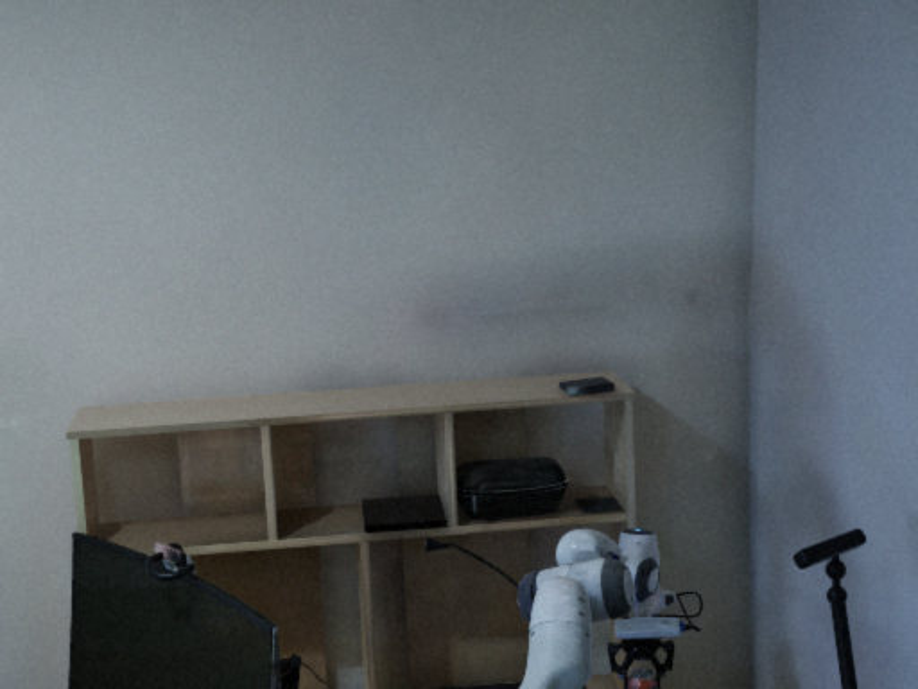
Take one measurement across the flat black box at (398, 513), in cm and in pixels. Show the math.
True span ≈ 18.4 cm
Edge pixels: (362, 516), (444, 510)
Span in the image = √((444 - 362)² + (516 - 510)²) = 82 px
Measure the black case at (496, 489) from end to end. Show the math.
True span ≈ 24.6 cm
Edge pixels: (457, 492), (568, 484)
Span in the image = √((568 - 457)² + (492 - 484)²) = 111 px
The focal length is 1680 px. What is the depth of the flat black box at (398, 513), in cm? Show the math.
Distance = focal length · true span / span in the image = 1680 · 18.4 / 82 = 377.0 cm
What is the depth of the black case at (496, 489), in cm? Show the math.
Distance = focal length · true span / span in the image = 1680 · 24.6 / 111 = 372.3 cm
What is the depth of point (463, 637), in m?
3.985
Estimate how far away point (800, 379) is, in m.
3.649
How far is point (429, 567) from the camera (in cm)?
394.4
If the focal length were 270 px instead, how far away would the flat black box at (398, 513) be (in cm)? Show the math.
Distance = focal length · true span / span in the image = 270 · 18.4 / 82 = 60.6 cm
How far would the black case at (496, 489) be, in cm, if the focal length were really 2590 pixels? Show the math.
Distance = focal length · true span / span in the image = 2590 · 24.6 / 111 = 574.0 cm
